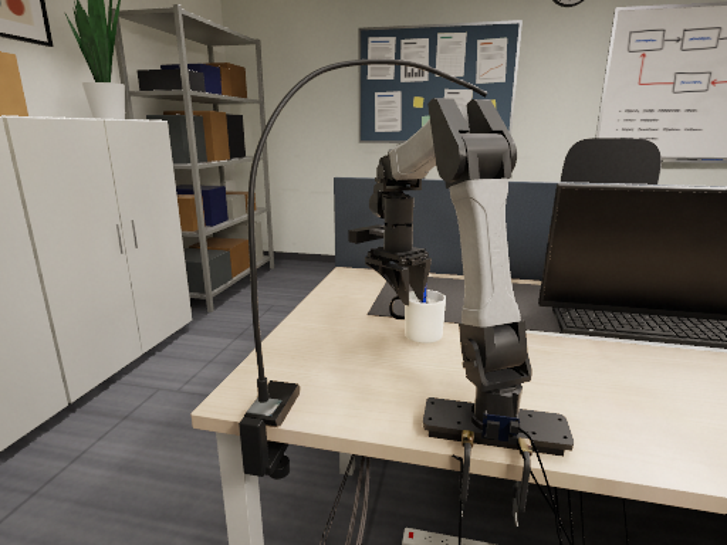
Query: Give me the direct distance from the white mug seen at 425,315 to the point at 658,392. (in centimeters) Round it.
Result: 41 centimeters.
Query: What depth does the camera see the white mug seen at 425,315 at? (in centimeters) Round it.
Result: 89 centimeters.
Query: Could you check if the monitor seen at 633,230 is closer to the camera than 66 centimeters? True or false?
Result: False.
